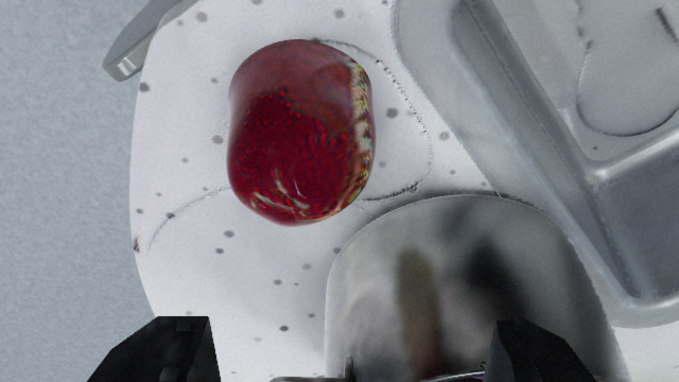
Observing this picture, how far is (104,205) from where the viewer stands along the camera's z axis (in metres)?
0.892

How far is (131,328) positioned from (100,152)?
1.315 ft

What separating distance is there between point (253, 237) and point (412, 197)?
0.181ft

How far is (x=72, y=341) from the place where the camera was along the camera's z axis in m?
1.100

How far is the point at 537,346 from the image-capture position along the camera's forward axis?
9.2 centimetres

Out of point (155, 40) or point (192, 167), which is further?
point (192, 167)

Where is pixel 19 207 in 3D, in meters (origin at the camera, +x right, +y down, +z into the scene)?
(-0.483, 0.025, 0.888)

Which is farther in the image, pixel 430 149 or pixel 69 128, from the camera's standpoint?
pixel 69 128

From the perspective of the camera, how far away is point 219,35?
0.153 metres

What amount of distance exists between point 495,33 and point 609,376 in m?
0.135

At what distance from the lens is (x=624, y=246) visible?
24.8cm

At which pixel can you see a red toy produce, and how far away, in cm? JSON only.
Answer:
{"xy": [292, 126], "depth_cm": 13.5}

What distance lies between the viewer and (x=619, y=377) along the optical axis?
14.7 cm

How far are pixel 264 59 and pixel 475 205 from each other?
0.077 m

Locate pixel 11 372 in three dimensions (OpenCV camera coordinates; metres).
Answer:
(-0.646, 0.358, 1.157)

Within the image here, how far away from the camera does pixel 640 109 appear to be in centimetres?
25.3

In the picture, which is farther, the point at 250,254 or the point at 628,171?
the point at 628,171

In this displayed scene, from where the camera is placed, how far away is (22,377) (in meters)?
1.167
